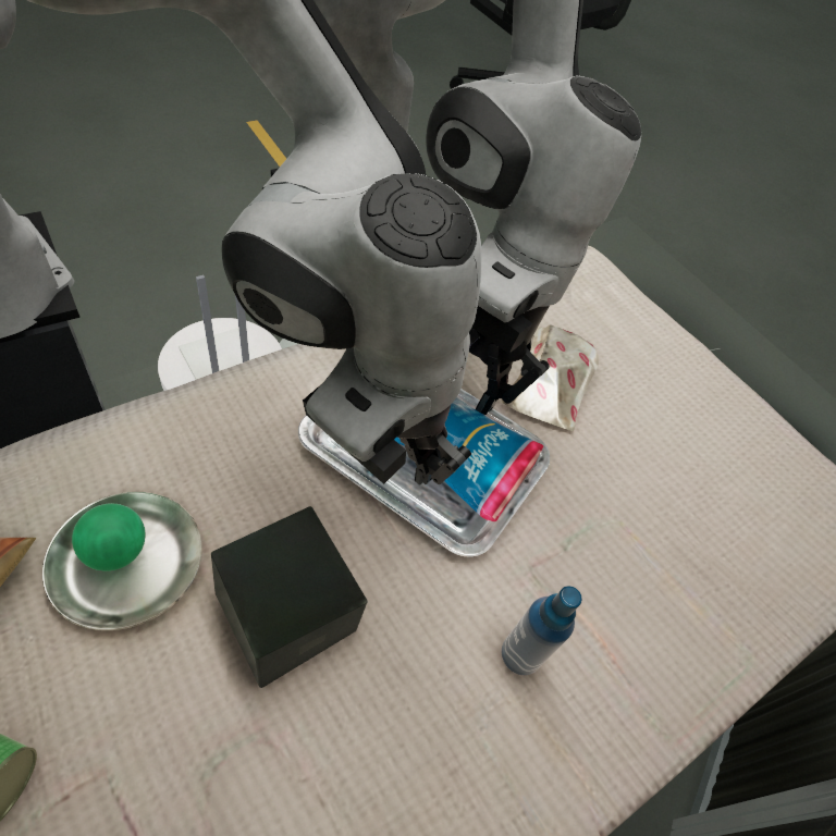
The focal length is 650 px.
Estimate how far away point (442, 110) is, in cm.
55.8
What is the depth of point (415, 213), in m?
0.38
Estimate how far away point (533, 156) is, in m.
0.53
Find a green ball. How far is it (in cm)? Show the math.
Pixel: (117, 528)
Endpoints: (84, 513), (132, 561)
Apparent size = √((132 − 84)² + (561 − 513)²) = 68 px
Real size ≈ 6.1 cm
Distance = focal length × real size / apparent size = 650 × 6.1 / 68 = 58.3 cm
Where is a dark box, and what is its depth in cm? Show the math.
Pixel: (318, 602)
Endpoints: (259, 529), (318, 654)
Apparent size = √((318 − 259)² + (654 − 529)²) = 138 px
Real size ≈ 12.7 cm
Distance = focal length × real size / apparent size = 650 × 12.7 / 138 = 59.8 cm
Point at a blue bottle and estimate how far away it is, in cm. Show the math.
Pixel: (529, 641)
Endpoints: (517, 623), (552, 653)
Apparent size = √((552 − 517)² + (653 − 623)²) = 46 px
Real size ≈ 3.9 cm
Distance = focal length × real size / apparent size = 650 × 3.9 / 46 = 55.1 cm
